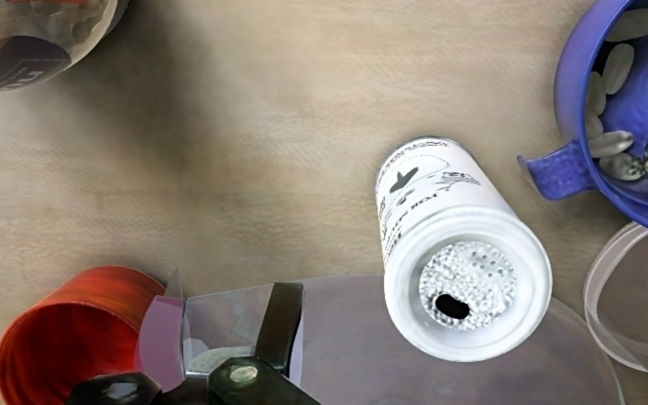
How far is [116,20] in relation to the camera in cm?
28.0

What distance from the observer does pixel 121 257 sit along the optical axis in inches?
12.51

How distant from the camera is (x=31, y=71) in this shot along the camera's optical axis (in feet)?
0.693

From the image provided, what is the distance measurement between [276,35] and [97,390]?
0.208 m

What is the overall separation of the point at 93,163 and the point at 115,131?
19 mm

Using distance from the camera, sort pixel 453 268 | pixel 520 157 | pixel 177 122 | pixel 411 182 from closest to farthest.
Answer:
pixel 453 268, pixel 411 182, pixel 520 157, pixel 177 122

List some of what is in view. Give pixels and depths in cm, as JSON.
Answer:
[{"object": "small white patterned shaker", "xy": [434, 207], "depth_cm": 20.0}]

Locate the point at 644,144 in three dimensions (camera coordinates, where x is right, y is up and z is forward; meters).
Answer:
(0.139, 0.025, 0.288)

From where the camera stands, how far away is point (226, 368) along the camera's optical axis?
110 millimetres

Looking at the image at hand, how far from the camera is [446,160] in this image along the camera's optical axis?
0.251 meters

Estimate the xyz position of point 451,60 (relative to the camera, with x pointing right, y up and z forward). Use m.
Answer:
(0.055, 0.061, 0.285)

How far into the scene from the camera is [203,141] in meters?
0.300

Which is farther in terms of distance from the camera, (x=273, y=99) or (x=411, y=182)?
(x=273, y=99)

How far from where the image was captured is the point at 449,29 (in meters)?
0.282

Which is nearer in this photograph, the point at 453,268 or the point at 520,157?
the point at 453,268

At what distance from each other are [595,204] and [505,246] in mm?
131

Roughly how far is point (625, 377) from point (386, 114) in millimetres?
175

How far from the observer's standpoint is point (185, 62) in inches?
11.42
